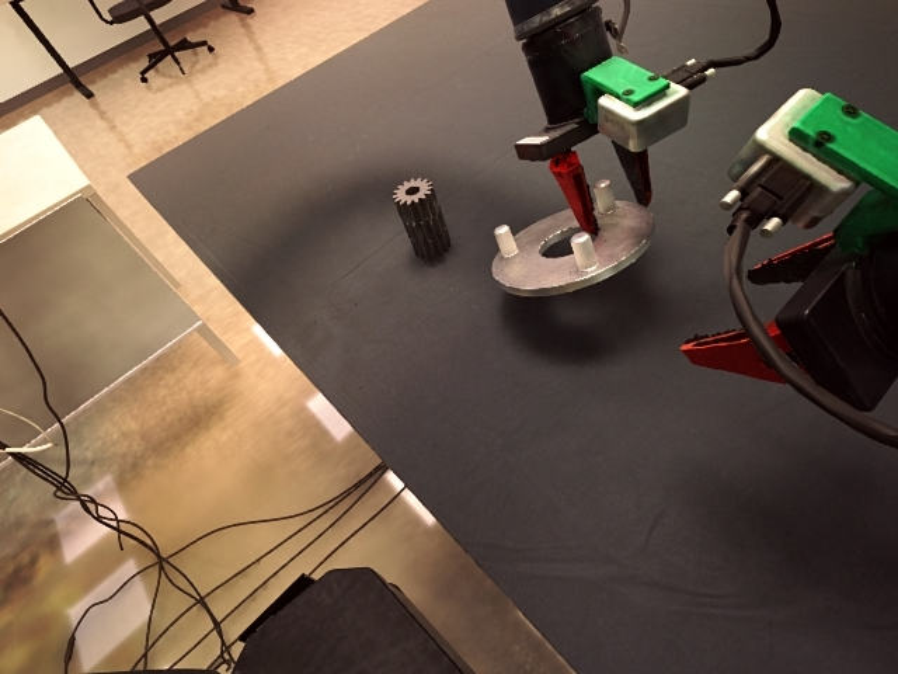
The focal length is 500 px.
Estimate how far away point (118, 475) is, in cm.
161.1
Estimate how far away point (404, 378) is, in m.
0.451
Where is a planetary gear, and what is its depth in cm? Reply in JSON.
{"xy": [432, 223], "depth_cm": 51.5}
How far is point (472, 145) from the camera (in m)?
0.666
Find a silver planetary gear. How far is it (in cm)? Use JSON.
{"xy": [421, 252], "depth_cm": 53.9}
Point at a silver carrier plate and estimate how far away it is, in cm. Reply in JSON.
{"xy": [622, 230], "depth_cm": 39.6}
